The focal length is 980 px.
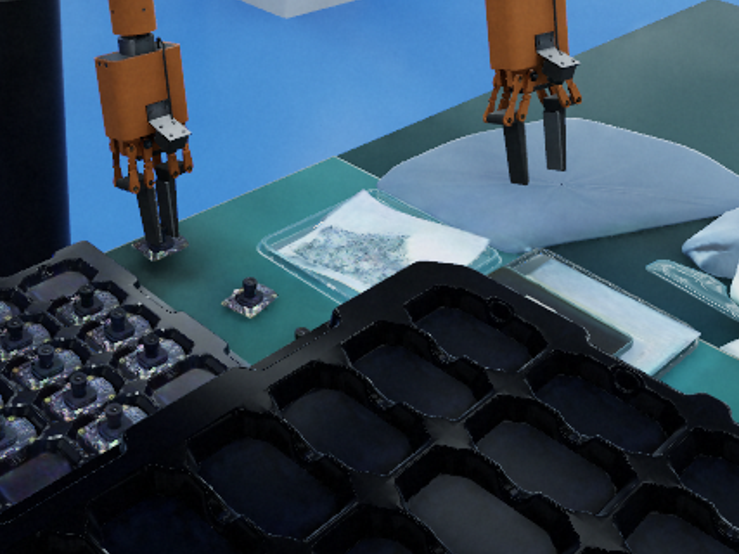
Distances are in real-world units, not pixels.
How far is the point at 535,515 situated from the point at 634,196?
0.908 meters

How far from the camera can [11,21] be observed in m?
1.074

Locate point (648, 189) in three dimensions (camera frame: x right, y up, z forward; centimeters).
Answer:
(36.9, 11.9, 130.3)

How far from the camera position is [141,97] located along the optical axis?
944 mm

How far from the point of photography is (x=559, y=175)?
4.294ft

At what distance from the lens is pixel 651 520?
448 mm

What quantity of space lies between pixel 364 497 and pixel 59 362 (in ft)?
1.775

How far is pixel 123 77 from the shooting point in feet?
3.025

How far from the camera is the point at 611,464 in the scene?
0.468 meters

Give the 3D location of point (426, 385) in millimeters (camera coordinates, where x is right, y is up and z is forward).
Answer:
(29, -53, 506)

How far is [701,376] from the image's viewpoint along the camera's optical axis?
99.7 centimetres

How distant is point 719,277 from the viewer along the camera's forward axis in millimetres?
1153

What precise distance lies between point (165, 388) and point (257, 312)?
14.2 centimetres

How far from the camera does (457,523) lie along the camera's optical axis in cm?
43.4

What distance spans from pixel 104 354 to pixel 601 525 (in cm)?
58.6

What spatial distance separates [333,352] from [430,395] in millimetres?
53

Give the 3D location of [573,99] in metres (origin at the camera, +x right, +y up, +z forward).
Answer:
(0.212, 0.186, 1.007)
